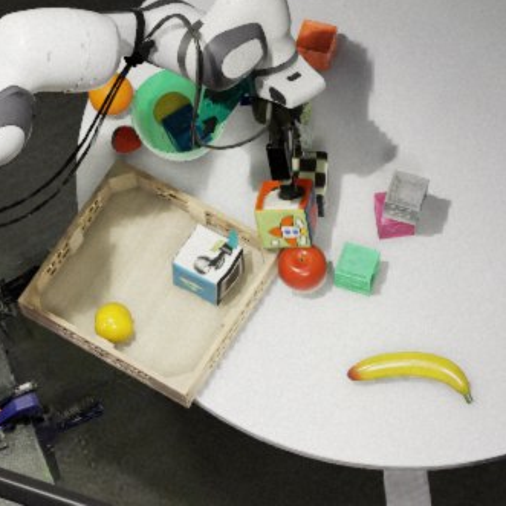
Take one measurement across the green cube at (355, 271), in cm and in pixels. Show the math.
Actual size ≈ 7.1 cm
Edge pixels: (351, 290), (363, 246)
Size in pixels = √((363 − 351)² + (290 − 246)²) = 46 px
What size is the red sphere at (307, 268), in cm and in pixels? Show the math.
Actual size ≈ 7.2 cm
Edge pixels: (278, 268), (326, 268)
Size in pixels = 326 − 278 = 48 px
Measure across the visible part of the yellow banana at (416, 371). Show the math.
Actual size ≈ 15.6 cm
Edge pixels: (361, 360), (469, 382)
Size in pixels = √((469 − 361)² + (382 − 360)²) = 110 px
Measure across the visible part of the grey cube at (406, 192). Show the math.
Actual size ≈ 7.6 cm
Edge pixels: (398, 221), (412, 174)
Size in pixels = √((412 − 398)² + (221 − 174)²) = 49 px
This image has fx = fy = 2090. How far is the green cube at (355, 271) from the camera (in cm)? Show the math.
Distance from the camera = focal length × actual size ÷ size in pixels = 2090 × 7.1 ÷ 46 = 322.6 cm
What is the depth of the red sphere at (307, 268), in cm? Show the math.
Distance from the camera = focal length × actual size ÷ size in pixels = 2090 × 7.2 ÷ 48 = 313.5 cm
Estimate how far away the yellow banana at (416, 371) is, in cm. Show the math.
Distance from the camera = focal length × actual size ÷ size in pixels = 2090 × 15.6 ÷ 110 = 296.4 cm
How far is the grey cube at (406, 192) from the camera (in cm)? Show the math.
Distance from the camera = focal length × actual size ÷ size in pixels = 2090 × 7.6 ÷ 49 = 324.2 cm
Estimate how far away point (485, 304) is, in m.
3.114
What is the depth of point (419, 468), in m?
3.023
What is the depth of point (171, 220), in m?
3.253
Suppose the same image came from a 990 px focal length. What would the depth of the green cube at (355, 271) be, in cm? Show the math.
Distance from the camera = focal length × actual size ÷ size in pixels = 990 × 7.1 ÷ 46 = 152.8 cm
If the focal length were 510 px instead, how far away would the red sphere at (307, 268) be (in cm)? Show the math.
Distance from the camera = focal length × actual size ÷ size in pixels = 510 × 7.2 ÷ 48 = 76.5 cm
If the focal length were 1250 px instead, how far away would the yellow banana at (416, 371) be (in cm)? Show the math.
Distance from the camera = focal length × actual size ÷ size in pixels = 1250 × 15.6 ÷ 110 = 177.3 cm
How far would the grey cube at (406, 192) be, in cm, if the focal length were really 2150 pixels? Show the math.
Distance from the camera = focal length × actual size ÷ size in pixels = 2150 × 7.6 ÷ 49 = 333.5 cm
